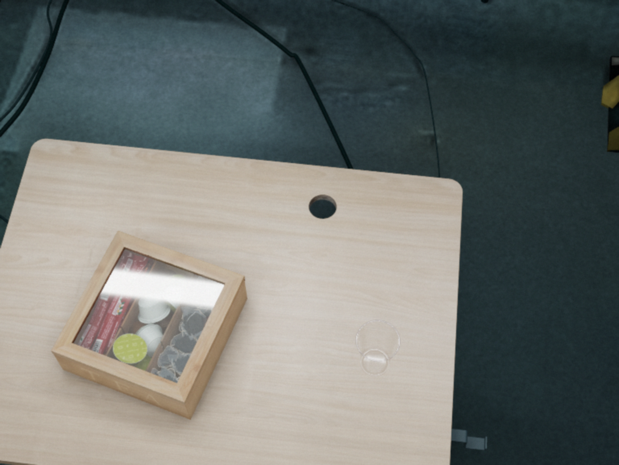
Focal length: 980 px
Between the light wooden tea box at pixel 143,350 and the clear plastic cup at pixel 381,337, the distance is 0.38m.
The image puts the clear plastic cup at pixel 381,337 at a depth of 1.58m.
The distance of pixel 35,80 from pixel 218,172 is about 1.14m.
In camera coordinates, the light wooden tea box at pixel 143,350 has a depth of 1.53m.
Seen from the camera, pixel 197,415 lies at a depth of 1.56m.
